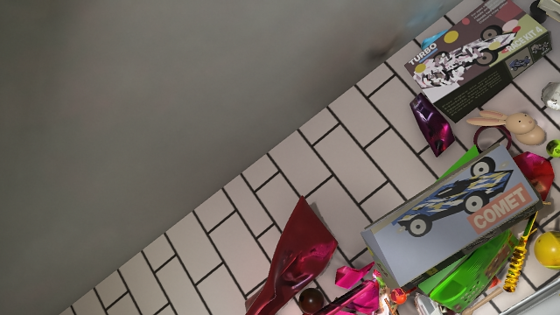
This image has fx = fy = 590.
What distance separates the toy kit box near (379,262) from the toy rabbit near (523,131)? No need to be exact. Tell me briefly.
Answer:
Around 34 centimetres, point to point.
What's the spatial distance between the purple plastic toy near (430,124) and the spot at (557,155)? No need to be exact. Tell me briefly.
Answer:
My estimate is 22 centimetres.
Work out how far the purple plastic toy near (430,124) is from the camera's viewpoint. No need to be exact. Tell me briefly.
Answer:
Looks like 109 centimetres.
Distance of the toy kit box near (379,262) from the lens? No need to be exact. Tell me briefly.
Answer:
Maybe 91 centimetres.
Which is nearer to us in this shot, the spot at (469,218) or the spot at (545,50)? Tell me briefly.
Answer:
The spot at (469,218), it seems.
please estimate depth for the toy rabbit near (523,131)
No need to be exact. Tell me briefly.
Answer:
About 100 centimetres.
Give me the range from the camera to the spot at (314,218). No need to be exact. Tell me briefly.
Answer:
Roughly 105 centimetres from the viewpoint.
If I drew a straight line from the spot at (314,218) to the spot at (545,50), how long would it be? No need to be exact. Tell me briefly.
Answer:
Somewhere around 51 centimetres.
